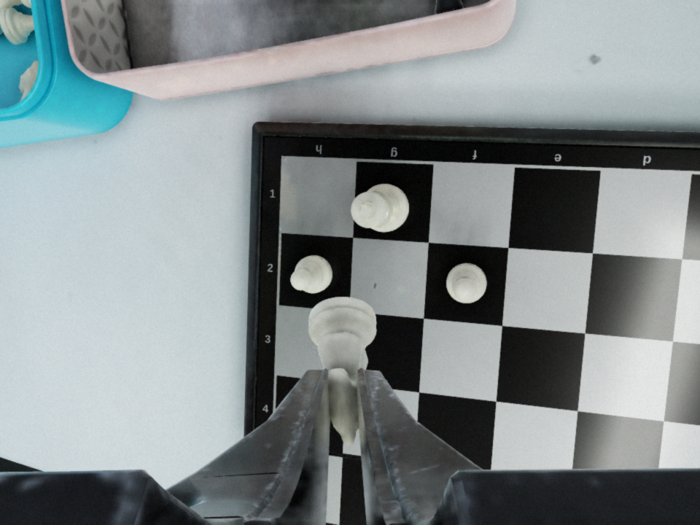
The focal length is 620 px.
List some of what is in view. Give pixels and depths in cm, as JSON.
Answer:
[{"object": "white pawn", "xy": [469, 278], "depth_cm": 23.6}]

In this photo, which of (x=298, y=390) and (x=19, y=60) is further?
(x=19, y=60)

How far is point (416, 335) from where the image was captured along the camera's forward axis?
0.260 metres

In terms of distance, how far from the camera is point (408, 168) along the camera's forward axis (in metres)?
0.253

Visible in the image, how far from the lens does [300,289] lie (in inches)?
9.65

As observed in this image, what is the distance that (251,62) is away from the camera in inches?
9.25

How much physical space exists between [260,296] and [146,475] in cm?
24.1

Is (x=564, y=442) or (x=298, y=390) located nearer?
(x=298, y=390)

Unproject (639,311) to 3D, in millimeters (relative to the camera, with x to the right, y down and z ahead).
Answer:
(111, 19, 240)

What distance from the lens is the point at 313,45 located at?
22.3cm

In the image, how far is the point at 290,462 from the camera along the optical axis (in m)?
0.087

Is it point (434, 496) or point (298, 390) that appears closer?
point (434, 496)

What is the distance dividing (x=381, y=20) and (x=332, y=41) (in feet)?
0.160

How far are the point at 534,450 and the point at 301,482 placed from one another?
7.65 inches

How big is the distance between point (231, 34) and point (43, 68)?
0.262 ft

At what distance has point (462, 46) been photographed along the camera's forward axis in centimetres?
25.1

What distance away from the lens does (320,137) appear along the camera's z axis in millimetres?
262

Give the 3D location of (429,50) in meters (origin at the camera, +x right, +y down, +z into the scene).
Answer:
(0.032, -0.085, 0.251)
